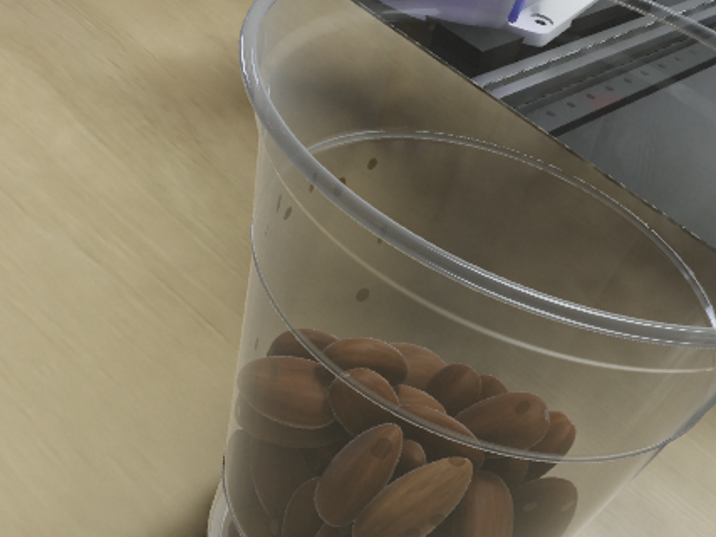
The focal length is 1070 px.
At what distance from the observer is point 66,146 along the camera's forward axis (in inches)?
12.92

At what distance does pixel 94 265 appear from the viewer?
29.0 centimetres

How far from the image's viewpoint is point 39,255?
0.29 meters

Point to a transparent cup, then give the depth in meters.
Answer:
(492, 57), 0.210 meters

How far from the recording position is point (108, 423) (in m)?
0.25
